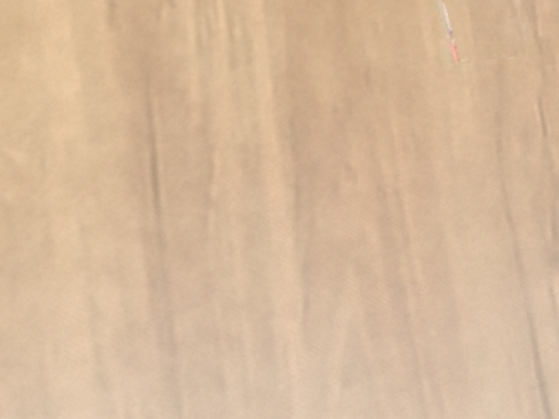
The depth of point column 323, row 379 is 2.33m.
Point column 468, row 84 lies at roughly 2.39m from the camera.
The depth of point column 502, row 71 is 2.39m.
Point column 114, row 101 sits 2.41m from the camera.
The distance between the camera and point column 30, row 158 comes out to 2.40m.
Relative to the camera, point column 445, row 90 sits at a depth of 2.39m.
The estimated depth of point column 364, row 137 from the camera is 2.38m.
